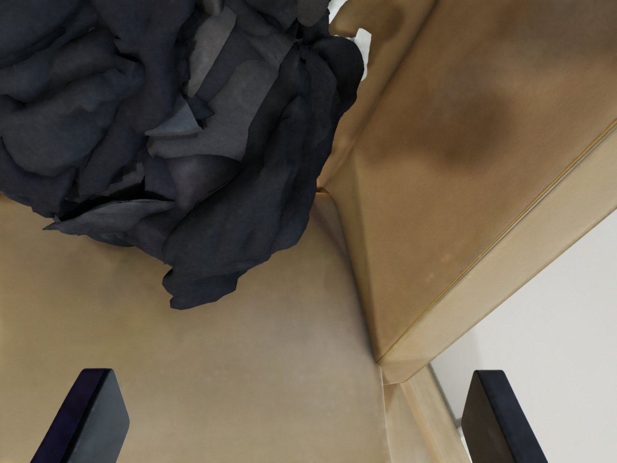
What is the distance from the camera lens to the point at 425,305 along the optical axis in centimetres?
50.8

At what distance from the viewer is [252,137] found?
1.155 feet

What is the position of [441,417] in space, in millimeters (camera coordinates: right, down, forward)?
(235, 327, 798)

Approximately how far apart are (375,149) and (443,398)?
0.53 meters

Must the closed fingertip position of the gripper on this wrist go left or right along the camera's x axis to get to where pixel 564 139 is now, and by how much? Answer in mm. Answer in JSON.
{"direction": "right", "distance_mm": 206}

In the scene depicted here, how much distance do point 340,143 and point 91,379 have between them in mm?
559

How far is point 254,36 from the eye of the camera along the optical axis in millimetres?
311

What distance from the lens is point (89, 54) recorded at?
10.51 inches

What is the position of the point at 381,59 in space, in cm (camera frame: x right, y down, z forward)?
(8.4, -19.9, 52.4)

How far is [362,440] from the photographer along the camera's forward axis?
54.9 cm

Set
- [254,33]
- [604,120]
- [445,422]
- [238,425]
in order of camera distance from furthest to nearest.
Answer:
[445,422] > [238,425] > [604,120] > [254,33]

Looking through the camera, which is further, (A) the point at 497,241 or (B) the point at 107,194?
(A) the point at 497,241

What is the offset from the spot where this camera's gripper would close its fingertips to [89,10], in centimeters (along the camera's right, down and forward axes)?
(-12.5, -16.4, 14.0)

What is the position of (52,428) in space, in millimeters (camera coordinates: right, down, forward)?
(-53, 41, 94)

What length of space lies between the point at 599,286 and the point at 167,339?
0.55 metres

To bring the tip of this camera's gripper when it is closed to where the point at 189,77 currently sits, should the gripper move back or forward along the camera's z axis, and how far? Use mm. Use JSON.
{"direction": "forward", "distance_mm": 188}

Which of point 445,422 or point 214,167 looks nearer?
point 214,167

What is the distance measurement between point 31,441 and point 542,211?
0.50 m

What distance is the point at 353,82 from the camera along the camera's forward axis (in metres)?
0.47

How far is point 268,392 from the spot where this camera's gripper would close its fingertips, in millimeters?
413

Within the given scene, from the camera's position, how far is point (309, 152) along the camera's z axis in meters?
0.40

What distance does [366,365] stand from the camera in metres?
0.59

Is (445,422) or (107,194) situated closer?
(107,194)

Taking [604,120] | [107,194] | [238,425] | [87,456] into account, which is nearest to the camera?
[87,456]

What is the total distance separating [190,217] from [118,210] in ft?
0.20

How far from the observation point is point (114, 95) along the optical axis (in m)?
0.27

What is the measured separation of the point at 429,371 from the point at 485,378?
0.81 metres
